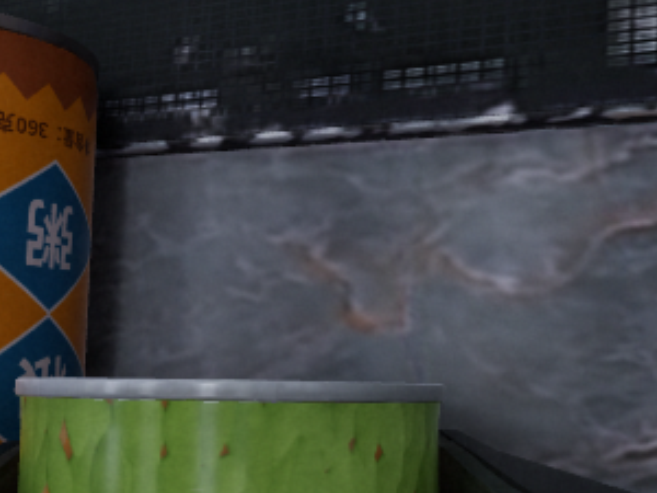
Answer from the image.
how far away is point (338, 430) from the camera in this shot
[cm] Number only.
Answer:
13.4
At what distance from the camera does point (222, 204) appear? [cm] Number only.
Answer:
21.8
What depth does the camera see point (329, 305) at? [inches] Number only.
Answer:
8.0
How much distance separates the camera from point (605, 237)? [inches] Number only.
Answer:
7.2
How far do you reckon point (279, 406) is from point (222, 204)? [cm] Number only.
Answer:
9.5
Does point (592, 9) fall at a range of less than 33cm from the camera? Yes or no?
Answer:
Yes.
